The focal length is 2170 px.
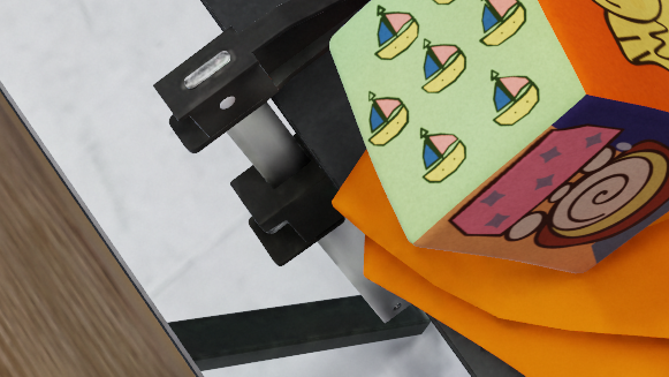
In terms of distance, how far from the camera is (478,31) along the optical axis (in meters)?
0.61

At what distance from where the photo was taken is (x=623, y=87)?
596mm

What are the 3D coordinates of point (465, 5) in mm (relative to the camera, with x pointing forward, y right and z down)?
(617, 37, -52)

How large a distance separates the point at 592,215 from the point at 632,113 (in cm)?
5.0

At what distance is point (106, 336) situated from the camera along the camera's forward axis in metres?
0.75

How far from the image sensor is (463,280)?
0.70m

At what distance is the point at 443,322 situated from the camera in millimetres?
705

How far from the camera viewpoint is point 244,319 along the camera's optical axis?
4.464ft

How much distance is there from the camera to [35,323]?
75.7cm

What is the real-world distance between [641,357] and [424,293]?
0.264ft

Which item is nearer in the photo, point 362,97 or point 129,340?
point 362,97

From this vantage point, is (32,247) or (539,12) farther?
(32,247)

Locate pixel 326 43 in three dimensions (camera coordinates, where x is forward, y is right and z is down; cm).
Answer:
(73.3, -0.3, -4.9)

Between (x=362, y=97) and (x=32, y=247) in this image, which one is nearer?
(x=362, y=97)

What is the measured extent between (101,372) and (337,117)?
0.12m

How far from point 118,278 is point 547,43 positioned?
0.720 feet

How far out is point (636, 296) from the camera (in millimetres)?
666
